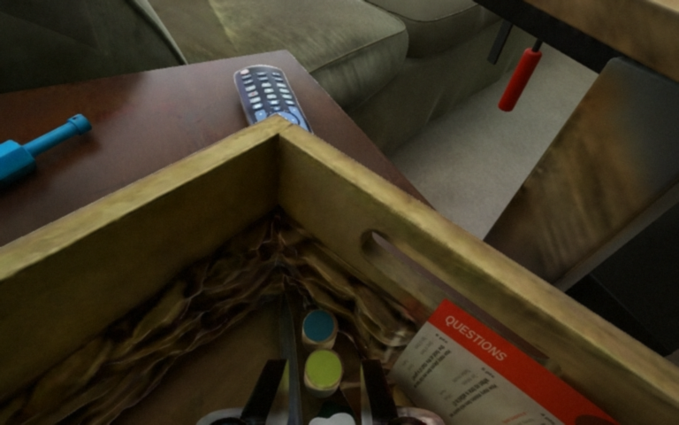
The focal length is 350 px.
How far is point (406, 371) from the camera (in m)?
0.161
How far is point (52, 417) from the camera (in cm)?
12.2
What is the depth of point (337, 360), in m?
0.167
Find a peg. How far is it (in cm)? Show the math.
Pixel: (319, 363)
Opposite edges: (324, 348), (324, 397)
Apparent span = 397 - 348 = 49 px
Real span ≈ 2.4 cm
Distance = focal length × real span / apparent span = 350 × 2.4 / 49 = 17.1 cm
